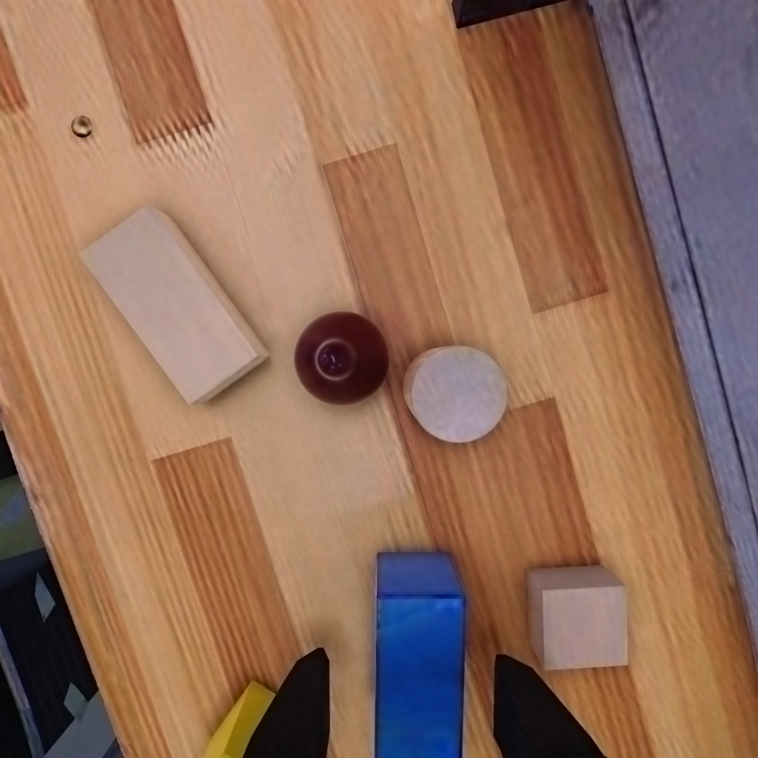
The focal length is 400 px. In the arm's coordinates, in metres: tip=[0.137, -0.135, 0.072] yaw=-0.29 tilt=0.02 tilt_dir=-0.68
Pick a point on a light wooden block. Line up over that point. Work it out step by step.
Light wooden block: pixel (196, 317)
Going straight down, the gripper lands at: (404, 630)
Offset right in the image ≈ -0.070 m
Offset up in the image ≈ 0.118 m
Image right, in the arm's axes = (cos(yaw), sin(yaw)) = (cos(-0.29), sin(-0.29)) = (0.958, -0.286)
Image up, in the arm's axes = (-sin(yaw), cos(yaw)) = (0.286, 0.958)
Move = offset right × image right + offset up × image up = -0.070 × (0.958, -0.286) + 0.118 × (0.286, 0.958) = (-0.033, 0.133) m
Goal = tip + move = (0.137, -0.135) + (-0.033, 0.133) = (0.104, -0.002) m
Length of the move = √((-0.033)² + 0.133²) = 0.137 m
Lined up before moving (within 0.02 m)? 0.137 ≥ 0.02, so no
